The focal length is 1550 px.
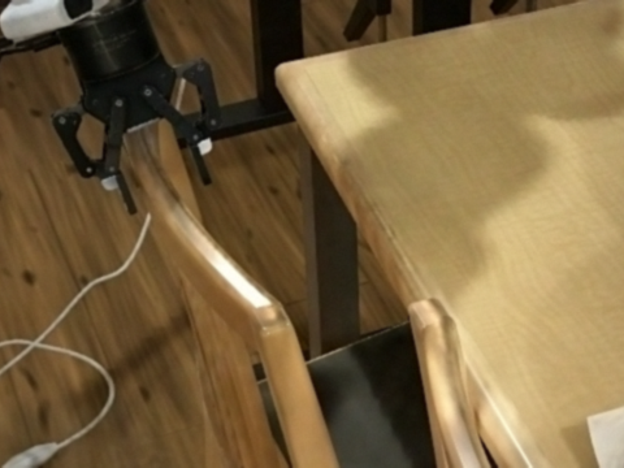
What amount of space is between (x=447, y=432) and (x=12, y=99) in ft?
7.100

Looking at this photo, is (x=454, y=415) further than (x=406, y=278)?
No

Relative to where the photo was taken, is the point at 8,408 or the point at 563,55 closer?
the point at 563,55

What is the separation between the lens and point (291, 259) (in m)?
2.643

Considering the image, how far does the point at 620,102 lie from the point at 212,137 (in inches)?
52.27

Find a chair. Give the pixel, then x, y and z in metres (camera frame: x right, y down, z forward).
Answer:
(445, 378), at (0.095, 0.104, 1.106)

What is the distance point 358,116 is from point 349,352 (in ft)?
1.056

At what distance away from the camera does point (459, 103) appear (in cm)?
158.8

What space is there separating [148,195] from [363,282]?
4.291 feet

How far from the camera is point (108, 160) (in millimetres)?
1312

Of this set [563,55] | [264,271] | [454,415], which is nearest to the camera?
[454,415]

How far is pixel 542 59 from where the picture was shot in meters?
1.649

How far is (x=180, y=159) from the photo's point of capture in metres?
1.578

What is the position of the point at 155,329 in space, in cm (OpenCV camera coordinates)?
(-25.3, 15.4, 251.2)

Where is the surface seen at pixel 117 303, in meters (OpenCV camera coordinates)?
(-0.321, 0.115, 2.567)

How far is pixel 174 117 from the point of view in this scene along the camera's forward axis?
131.3cm

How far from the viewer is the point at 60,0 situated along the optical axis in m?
1.210

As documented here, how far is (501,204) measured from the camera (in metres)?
1.448
